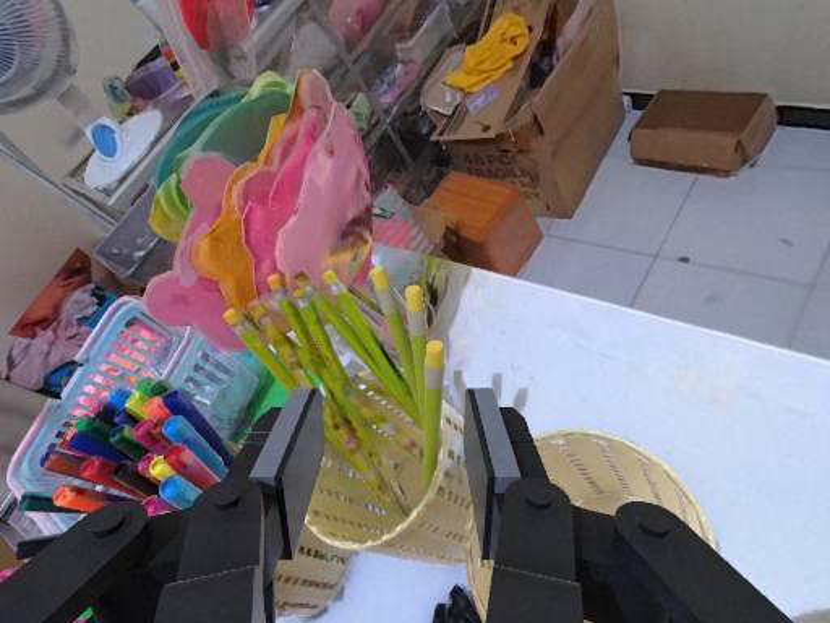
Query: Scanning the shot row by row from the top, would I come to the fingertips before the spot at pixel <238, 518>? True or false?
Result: True.
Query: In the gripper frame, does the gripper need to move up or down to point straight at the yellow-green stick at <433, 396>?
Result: Move the gripper down.
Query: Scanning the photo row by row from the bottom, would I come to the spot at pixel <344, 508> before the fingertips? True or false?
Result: True.
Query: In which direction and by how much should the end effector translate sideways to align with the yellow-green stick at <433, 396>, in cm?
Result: Estimate: 1.3 cm to the right.
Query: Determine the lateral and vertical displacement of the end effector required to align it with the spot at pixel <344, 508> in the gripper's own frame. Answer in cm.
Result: The gripper should go 3.2 cm to the left and 11.9 cm down.
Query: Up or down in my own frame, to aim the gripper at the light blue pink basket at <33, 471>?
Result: Shift down.
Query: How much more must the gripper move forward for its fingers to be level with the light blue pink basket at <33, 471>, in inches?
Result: 7.2 in more.
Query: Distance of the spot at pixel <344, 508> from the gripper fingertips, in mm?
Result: Distance is 156 mm.
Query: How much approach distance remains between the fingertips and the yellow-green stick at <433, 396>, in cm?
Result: Close to 4.8 cm.
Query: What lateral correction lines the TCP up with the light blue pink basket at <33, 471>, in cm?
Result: That's 28.0 cm to the left.
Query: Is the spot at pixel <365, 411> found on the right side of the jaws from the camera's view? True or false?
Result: false
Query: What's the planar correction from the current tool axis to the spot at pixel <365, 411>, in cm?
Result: Aligning the claw with the spot at pixel <365, 411> in the tool frame takes 1.9 cm to the left and 6.2 cm down.
